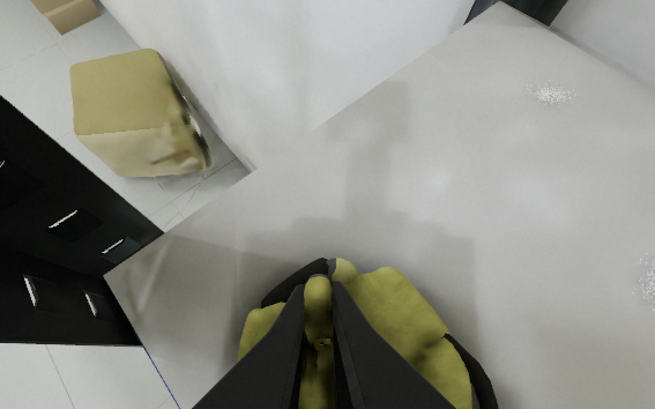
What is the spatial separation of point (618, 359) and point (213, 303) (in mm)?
171

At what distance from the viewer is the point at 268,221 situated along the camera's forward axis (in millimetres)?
154

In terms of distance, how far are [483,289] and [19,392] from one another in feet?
4.66

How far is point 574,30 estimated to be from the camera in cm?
22.0

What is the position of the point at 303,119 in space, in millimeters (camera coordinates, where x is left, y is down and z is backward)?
(52, -161, -607)

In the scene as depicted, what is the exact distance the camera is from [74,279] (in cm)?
11.8

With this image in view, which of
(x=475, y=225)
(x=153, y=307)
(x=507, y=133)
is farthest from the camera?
(x=507, y=133)

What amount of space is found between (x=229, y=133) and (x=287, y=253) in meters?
1.13

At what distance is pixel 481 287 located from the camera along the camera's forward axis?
0.480 ft

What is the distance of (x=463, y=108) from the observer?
19.1cm

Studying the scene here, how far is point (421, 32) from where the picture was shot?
0.998 ft

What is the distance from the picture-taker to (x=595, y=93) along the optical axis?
0.20 meters

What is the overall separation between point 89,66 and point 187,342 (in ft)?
4.61

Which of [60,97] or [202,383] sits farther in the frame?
[60,97]

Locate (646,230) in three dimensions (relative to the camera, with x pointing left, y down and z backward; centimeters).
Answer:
(-15.1, 1.3, -16.3)

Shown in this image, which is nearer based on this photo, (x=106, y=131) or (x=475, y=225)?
(x=475, y=225)

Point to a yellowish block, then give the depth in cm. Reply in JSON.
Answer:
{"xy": [111, 111], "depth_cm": 102.3}

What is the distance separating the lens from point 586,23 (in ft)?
0.70
